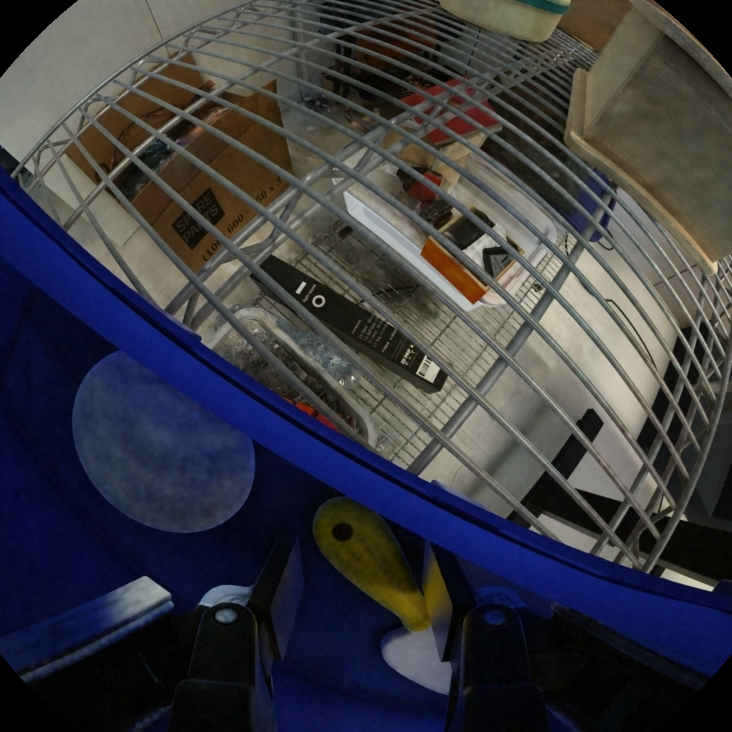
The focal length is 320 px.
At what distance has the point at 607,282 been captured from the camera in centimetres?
91.9

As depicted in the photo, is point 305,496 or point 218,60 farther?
point 218,60

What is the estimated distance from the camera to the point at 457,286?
0.548 meters

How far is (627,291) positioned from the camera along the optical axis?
12.2cm

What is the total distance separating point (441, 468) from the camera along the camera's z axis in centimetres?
80.6

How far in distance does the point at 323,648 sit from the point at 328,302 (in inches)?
21.89

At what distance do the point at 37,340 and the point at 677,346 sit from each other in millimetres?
1643

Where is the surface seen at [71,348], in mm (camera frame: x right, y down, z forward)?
(-133, -8, 102)

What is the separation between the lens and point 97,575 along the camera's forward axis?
7.0cm

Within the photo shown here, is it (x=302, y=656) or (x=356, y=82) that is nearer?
(x=302, y=656)

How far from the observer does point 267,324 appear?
56.2cm

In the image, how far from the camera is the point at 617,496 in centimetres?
80.9

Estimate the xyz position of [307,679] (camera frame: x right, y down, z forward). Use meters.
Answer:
(-0.023, 0.126, 0.084)

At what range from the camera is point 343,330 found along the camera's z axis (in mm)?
587

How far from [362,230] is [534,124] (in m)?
0.139

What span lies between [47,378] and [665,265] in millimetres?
1554

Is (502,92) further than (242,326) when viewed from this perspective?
Yes

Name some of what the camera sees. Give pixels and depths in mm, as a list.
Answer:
- wooden box (618,126): 102 mm
